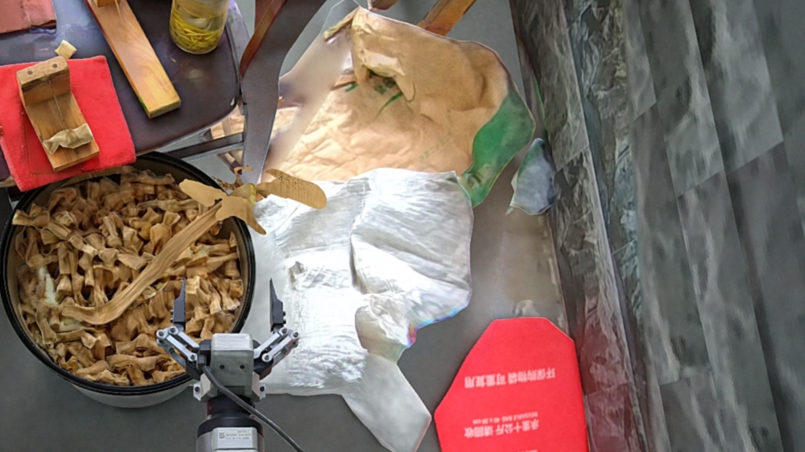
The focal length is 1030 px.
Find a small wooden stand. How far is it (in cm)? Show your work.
Position in the image: (58, 104)
Edge pixels: (37, 63), (75, 164)
Size in the image = √((75 - 37)² + (164 - 63)²) = 108 px
Real size ≈ 12.8 cm
Distance from the camera = focal length · real size / size in the image = 1030 · 12.8 / 108 = 122.1 cm
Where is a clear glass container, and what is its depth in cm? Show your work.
Position in the image: (193, 34)
Edge pixels: (172, 2), (227, 11)
Size in the image = √((227 - 172)² + (11 - 2)²) = 56 px
Real size ≈ 6.9 cm
Distance from the camera = focal length · real size / size in the image = 1030 · 6.9 / 56 = 126.9 cm
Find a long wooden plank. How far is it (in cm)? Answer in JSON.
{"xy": [113, 21], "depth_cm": 133.4}
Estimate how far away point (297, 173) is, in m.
1.813
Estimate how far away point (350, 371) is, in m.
1.580
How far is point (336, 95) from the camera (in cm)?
184.0
